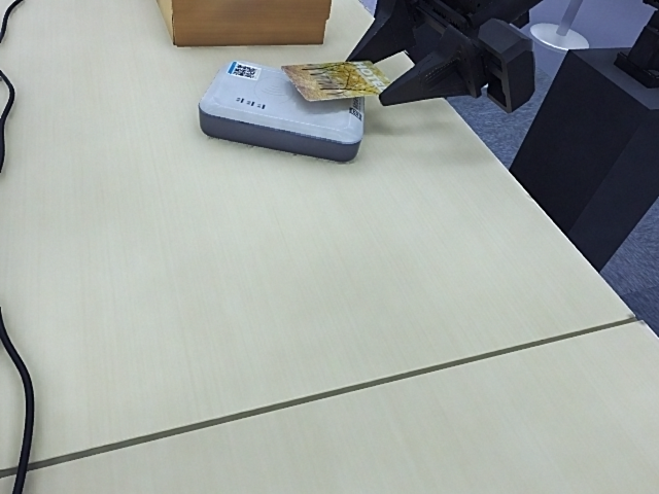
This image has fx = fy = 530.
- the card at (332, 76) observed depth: 430mm
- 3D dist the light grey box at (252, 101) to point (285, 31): 162mm
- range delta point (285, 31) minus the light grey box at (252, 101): 123mm
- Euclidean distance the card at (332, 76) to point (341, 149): 68mm
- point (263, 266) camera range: 329mm
